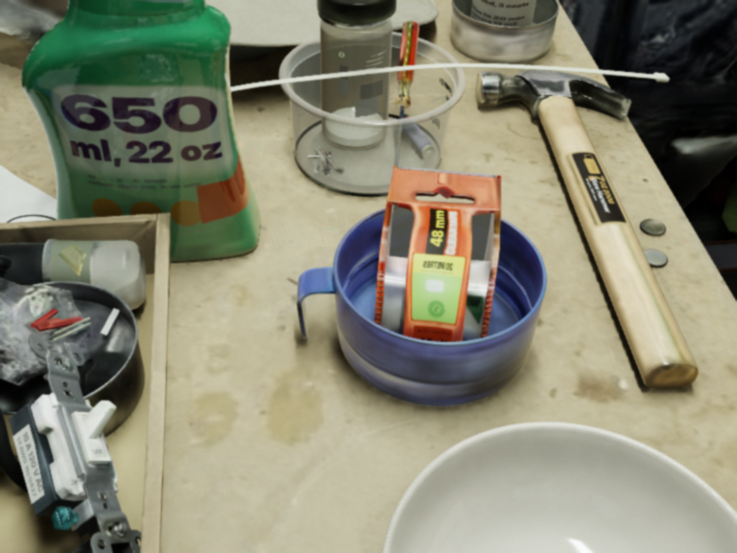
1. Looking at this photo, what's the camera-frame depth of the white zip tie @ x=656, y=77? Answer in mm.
around 581 mm
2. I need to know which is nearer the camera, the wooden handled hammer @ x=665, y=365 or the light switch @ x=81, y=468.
the light switch
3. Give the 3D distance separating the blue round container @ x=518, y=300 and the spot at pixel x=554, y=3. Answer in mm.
around 336 mm
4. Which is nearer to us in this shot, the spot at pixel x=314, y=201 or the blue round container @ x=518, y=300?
the blue round container @ x=518, y=300
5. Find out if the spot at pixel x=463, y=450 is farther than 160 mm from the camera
yes
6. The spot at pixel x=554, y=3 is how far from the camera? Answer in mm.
around 693 mm
